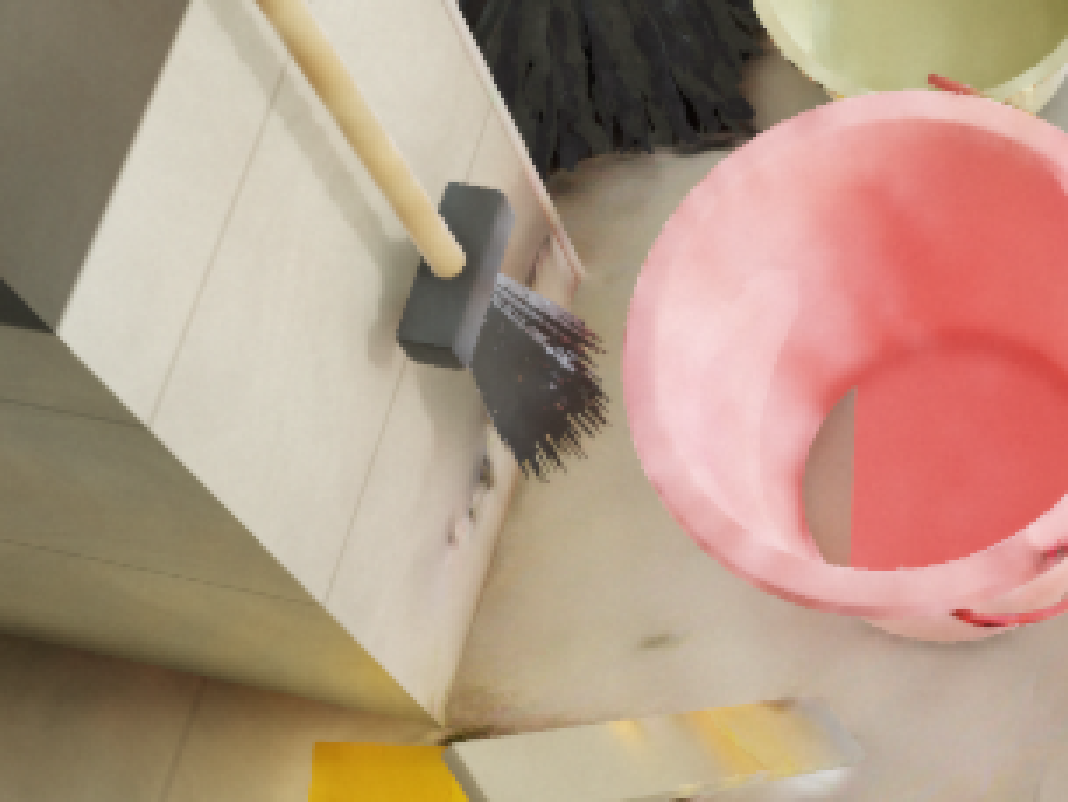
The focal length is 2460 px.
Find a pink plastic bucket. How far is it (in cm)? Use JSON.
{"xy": [1013, 274], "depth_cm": 173.0}
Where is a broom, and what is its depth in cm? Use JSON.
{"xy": [460, 239], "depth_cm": 149.0}
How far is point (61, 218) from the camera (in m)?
1.105
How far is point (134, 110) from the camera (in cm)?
115.6
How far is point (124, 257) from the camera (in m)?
1.168
